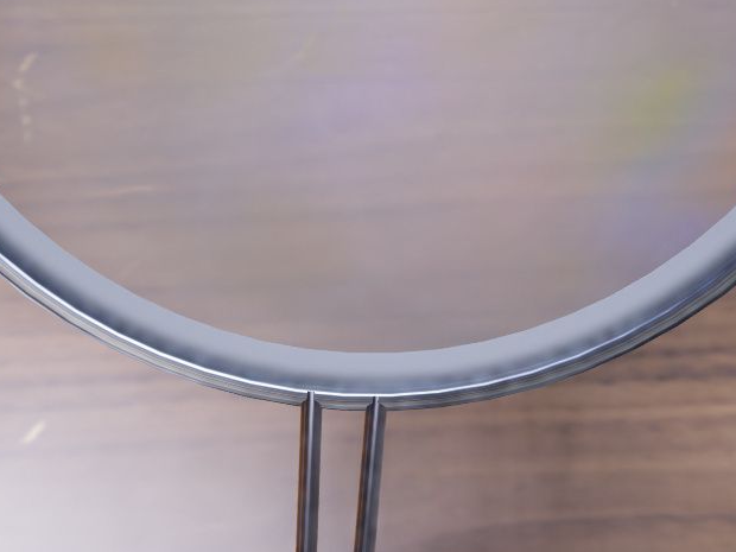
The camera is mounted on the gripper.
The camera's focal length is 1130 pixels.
[INFO] the point at (0,329) camera depth (centimeters): 22.7
[INFO] point-to-point distance the point at (0,329)–the point at (725,386) (centimeters): 14.7
[INFO] camera-to-point at (224,410) distance (centimeters): 22.7
[INFO] closer to viewer the point at (516,451) vs the point at (44,306): point at (44,306)
